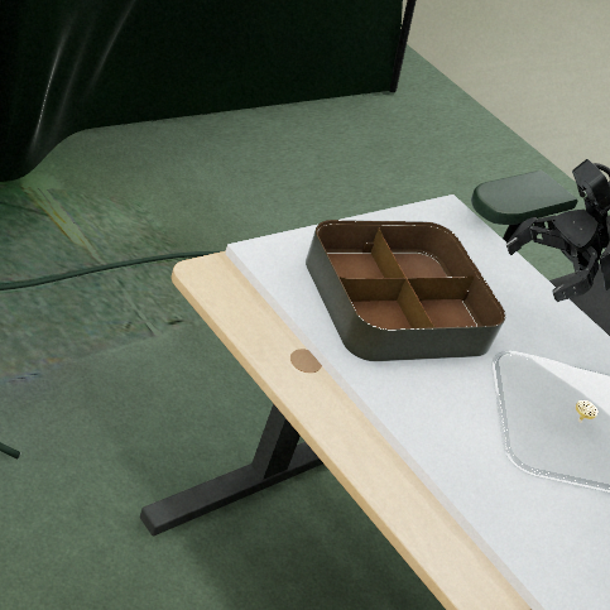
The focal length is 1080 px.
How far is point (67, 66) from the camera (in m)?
2.60
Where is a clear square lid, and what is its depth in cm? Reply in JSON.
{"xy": [560, 406], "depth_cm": 161.2}
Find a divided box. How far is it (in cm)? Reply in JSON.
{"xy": [412, 270], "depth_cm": 178.3}
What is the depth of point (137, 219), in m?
2.65
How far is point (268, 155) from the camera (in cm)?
306.0
